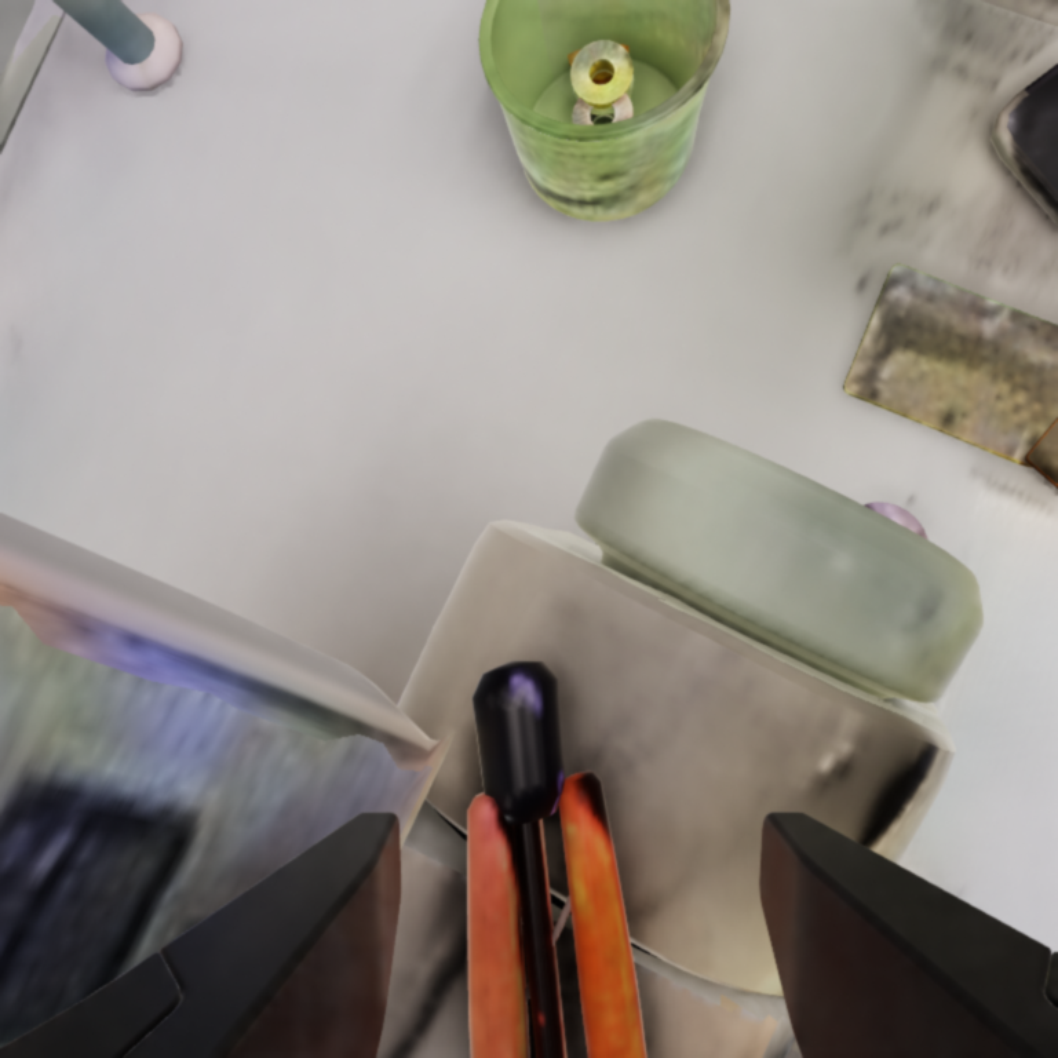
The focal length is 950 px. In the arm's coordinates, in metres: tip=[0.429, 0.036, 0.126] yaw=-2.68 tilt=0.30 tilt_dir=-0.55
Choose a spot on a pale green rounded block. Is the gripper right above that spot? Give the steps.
Pale green rounded block: pixel (650, 482)
Going straight down, the gripper lands at: (606, 789)
Offset right in the picture ≈ 0.007 m
Offset up in the picture ≈ 0.047 m
Picture right, in the arm's axes = (cos(yaw), sin(yaw)) = (cos(-2.68), sin(-2.68)) = (-0.895, -0.445)
Picture up, in the arm's axes = (-sin(yaw), cos(yaw)) = (0.445, -0.895)
Move = offset right × picture right + offset up × picture up = 0.007 × (-0.895, -0.445) + 0.047 × (0.445, -0.895) = (0.015, -0.045) m
New position = tip + move = (0.429, 0.036) + (0.015, -0.045) = (0.444, -0.009) m
Length of the move = √(0.015² + (-0.045)²) = 0.047 m
Lined up (within 0.02 m)? 0.047 ≥ 0.02, so no
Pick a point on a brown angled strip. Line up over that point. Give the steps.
Brown angled strip: pixel (970, 362)
Going straight down, the gripper lands at: (606, 789)
Offset right in the picture ≈ 0.112 m
Offset up in the picture ≈ 0.105 m
Picture right, in the arm's axes = (cos(yaw), sin(yaw)) = (cos(-2.68), sin(-2.68)) = (-0.895, -0.445)
Picture up, in the arm's axes = (-sin(yaw), cos(yaw)) = (0.445, -0.895)
Move = offset right × picture right + offset up × picture up = 0.112 × (-0.895, -0.445) + 0.105 × (0.445, -0.895) = (-0.054, -0.144) m
New position = tip + move = (0.429, 0.036) + (-0.054, -0.144) = (0.375, -0.108) m
Length of the move = √((-0.054)² + (-0.144)²) = 0.154 m
Lined up already (within 0.02 m)? 0.154 ≥ 0.02, so no
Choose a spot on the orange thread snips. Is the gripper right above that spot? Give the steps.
Orange thread snips: pixel (510, 807)
Going straight down, the gripper lands at: (606, 789)
Offset right in the picture ≈ -0.012 m
Offset up in the picture ≈ -0.002 m
Picture right, in the arm's axes = (cos(yaw), sin(yaw)) = (cos(-2.68), sin(-2.68)) = (-0.895, -0.445)
Picture up, in the arm's axes = (-sin(yaw), cos(yaw)) = (0.445, -0.895)
Move = offset right × picture right + offset up × picture up = -0.012 × (-0.895, -0.445) + (-0.002) × (0.445, -0.895) = (0.010, 0.007) m
New position = tip + move = (0.429, 0.036) + (0.010, 0.007) = (0.439, 0.043) m
Length of the move = √(0.010² + 0.007²) = 0.012 m
Lined up (within 0.02 m)? 0.012 < 0.02, so yes
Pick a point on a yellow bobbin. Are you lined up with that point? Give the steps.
Yellow bobbin: pixel (588, 61)
Going straight down, the gripper lands at: (606, 789)
Offset right in the picture ≈ -0.020 m
Offset up in the picture ≈ 0.216 m
Picture right, in the arm's axes = (cos(yaw), sin(yaw)) = (cos(-2.68), sin(-2.68)) = (-0.895, -0.445)
Picture up, in the arm's axes = (-sin(yaw), cos(yaw)) = (0.445, -0.895)
Move = offset right × picture right + offset up × picture up = -0.020 × (-0.895, -0.445) + 0.216 × (0.445, -0.895) = (0.114, -0.184) m
New position = tip + move = (0.429, 0.036) + (0.114, -0.184) = (0.543, -0.148) m
Length of the move = √(0.114² + (-0.184)²) = 0.216 m
Lined up (within 0.02 m)? 0.216 ≥ 0.02, so no
